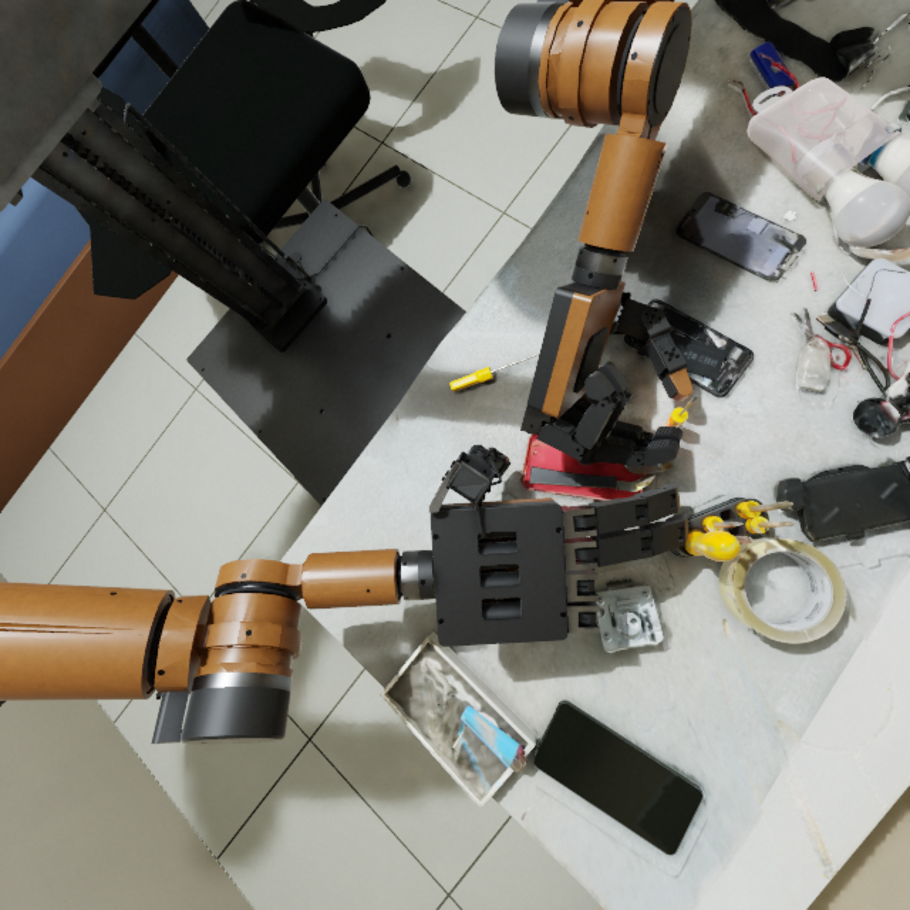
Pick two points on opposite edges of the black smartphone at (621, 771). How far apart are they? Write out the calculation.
Physical size ≈ 8.0 cm
Endpoints: (597, 808), (638, 746)
Size in the image = √((638 − 597)² + (808 − 746)²) = 74 px
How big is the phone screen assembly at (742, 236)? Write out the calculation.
Physical size ≈ 13.9 cm
Endpoints: (688, 209), (794, 262)
Size in the image = √((794 − 688)² + (262 − 209)²) = 119 px
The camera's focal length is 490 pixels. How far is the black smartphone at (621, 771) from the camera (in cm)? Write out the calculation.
Depth = focal length × physical size / size in the image = 490 × 8.0 / 74 = 53.0 cm
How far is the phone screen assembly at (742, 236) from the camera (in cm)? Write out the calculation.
Depth = focal length × physical size / size in the image = 490 × 13.9 / 119 = 57.2 cm
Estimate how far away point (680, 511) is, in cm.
56.1
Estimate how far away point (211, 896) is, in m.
1.33
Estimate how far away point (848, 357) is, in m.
0.54
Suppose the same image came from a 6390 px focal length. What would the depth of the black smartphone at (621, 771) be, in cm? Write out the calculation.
Depth = focal length × physical size / size in the image = 6390 × 8.0 / 74 = 690.8 cm
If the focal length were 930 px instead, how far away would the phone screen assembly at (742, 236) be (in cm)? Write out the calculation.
Depth = focal length × physical size / size in the image = 930 × 13.9 / 119 = 108.6 cm
